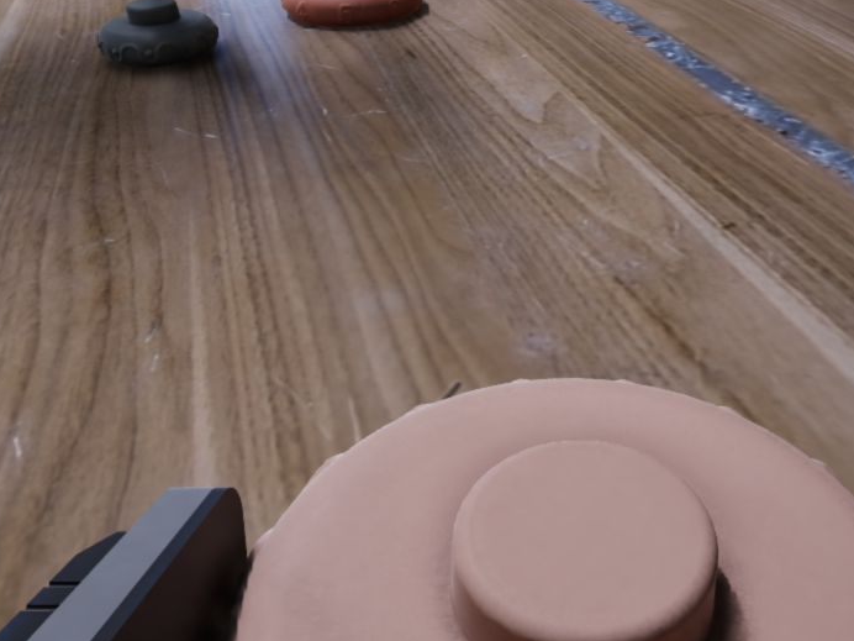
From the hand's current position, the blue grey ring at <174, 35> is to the left.
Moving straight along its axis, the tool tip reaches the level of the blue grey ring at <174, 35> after 0.387 meters.
